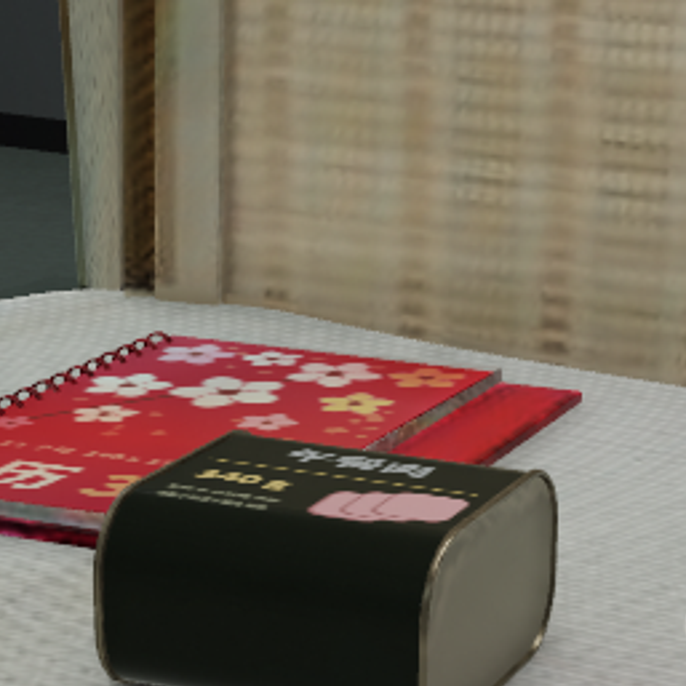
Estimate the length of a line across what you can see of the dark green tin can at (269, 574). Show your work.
True span ≈ 12.1 cm
Edges: (96, 551), (549, 612)
Span in the image = √((549 − 96)² + (612 − 551)²) = 457 px
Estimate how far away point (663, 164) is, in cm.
93.9
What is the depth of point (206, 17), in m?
0.968
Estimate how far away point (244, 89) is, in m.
0.978
